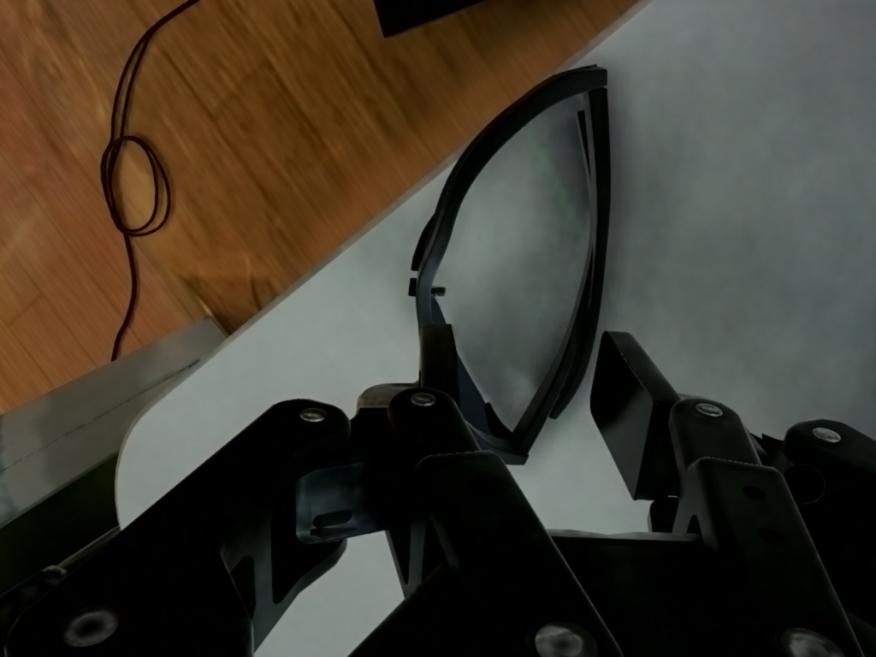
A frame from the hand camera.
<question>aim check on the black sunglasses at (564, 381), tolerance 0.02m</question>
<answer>no</answer>
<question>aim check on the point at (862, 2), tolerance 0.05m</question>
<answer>no</answer>
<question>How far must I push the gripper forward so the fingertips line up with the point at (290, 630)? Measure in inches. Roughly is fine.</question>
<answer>about 5in</answer>
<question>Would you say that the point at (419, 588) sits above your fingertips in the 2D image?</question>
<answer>no</answer>
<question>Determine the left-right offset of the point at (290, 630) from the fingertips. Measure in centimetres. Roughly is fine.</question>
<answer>9cm left</answer>
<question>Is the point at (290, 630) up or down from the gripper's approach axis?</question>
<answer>down</answer>
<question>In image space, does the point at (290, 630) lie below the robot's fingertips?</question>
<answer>yes</answer>
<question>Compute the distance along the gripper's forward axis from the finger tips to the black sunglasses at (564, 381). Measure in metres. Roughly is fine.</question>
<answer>about 0.06m</answer>
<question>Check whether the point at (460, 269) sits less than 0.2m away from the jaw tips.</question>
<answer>yes</answer>
